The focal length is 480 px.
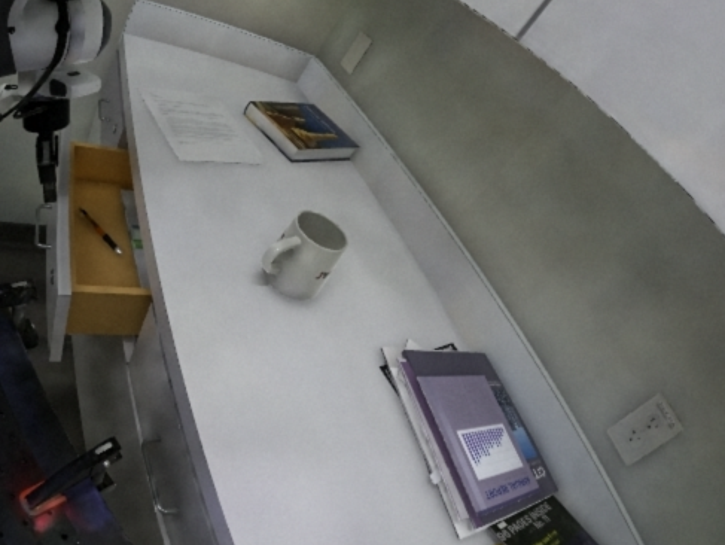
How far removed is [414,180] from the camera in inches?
42.22

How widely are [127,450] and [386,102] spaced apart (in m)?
0.983

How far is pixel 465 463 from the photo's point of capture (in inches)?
24.79

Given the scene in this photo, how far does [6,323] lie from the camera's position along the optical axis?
407 mm

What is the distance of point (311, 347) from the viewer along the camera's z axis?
669mm

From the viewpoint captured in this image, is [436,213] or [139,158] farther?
[436,213]

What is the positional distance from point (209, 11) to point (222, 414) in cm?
114.4

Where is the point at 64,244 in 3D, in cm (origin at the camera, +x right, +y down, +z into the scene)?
(-42.0, -4.5, 58.8)

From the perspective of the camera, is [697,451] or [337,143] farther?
[337,143]

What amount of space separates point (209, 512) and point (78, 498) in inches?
5.95

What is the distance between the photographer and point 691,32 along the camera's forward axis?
369 millimetres

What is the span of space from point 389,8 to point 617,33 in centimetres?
90.7

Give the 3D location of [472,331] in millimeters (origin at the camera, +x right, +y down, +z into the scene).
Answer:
(215, 113, 910)

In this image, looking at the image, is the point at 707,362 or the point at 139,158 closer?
the point at 707,362

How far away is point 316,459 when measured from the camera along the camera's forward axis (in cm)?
53.8

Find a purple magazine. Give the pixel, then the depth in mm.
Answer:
(484, 441), 690 mm

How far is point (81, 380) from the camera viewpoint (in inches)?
42.19

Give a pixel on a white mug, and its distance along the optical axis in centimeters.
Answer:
(301, 244), 66.5 centimeters

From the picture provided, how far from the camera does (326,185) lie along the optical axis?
41.28 inches
